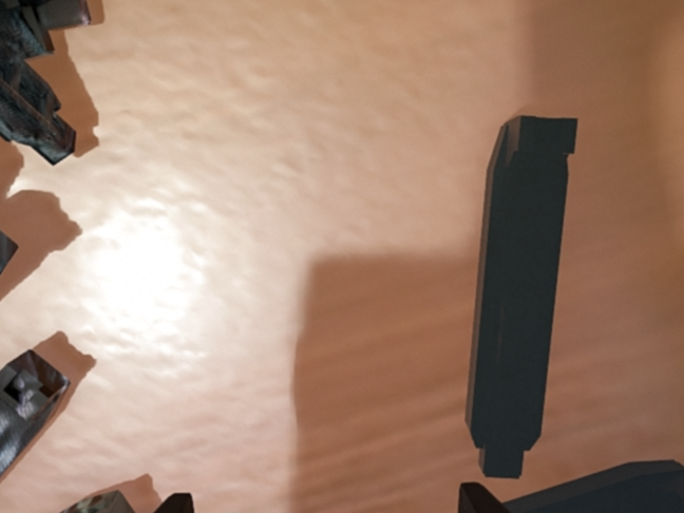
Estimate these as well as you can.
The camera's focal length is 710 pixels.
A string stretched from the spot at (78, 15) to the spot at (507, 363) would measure eleven centimetres.
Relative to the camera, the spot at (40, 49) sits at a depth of fourteen centimetres.
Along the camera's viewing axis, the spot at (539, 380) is fifteen centimetres out.
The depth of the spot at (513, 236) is fifteen centimetres.
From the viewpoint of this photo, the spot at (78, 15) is fourteen centimetres away.
